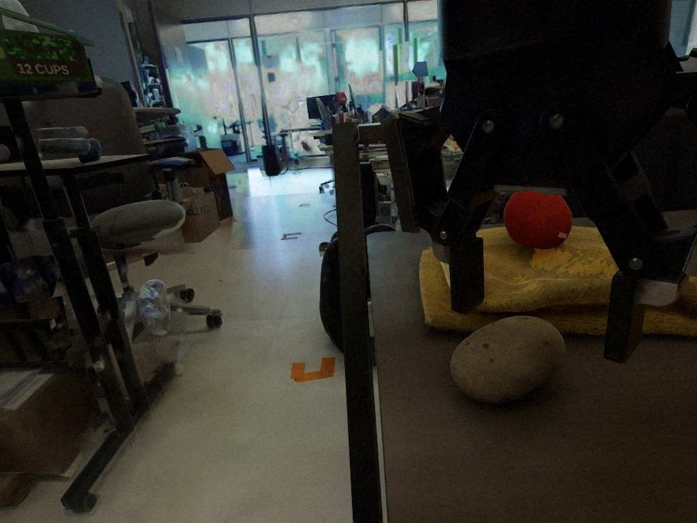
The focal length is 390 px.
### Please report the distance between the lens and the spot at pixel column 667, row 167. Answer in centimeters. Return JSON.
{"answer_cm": 117.9}

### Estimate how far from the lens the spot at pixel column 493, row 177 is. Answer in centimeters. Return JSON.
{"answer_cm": 16.8}

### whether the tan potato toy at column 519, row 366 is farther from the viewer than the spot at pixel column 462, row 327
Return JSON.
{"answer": false}

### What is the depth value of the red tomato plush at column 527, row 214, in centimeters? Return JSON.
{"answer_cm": 31.3}

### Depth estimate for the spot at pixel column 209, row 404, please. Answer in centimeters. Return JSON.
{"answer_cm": 127.7}

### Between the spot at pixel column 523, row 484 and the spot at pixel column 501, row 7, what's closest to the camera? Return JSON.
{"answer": "spot at pixel column 501, row 7"}

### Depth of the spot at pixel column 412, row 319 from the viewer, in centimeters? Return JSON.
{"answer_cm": 28.4}

